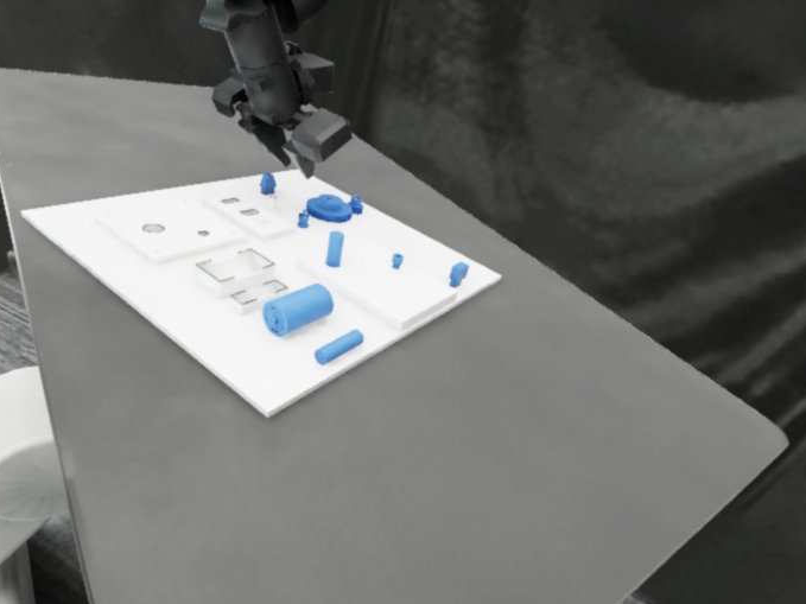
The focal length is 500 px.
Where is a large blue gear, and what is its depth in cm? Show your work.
Pixel: (328, 213)
Edges: (306, 205), (352, 211)
Apparent span = √((352 − 306)² + (211 − 205)²) = 46 px
Physical span ≈ 6.1 cm
Depth = focal length × physical span ÷ apparent span = 500 × 6.1 ÷ 46 = 66.3 cm
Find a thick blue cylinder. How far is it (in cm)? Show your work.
Pixel: (283, 315)
Edges: (264, 323), (330, 295)
Apparent span = √((330 − 264)² + (323 − 295)²) = 72 px
Physical span ≈ 6.6 cm
Depth = focal length × physical span ÷ apparent span = 500 × 6.6 ÷ 72 = 45.8 cm
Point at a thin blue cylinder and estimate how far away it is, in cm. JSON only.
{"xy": [332, 351], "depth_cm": 43.5}
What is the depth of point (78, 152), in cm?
68.0
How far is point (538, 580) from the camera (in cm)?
32.6
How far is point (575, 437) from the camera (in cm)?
44.7
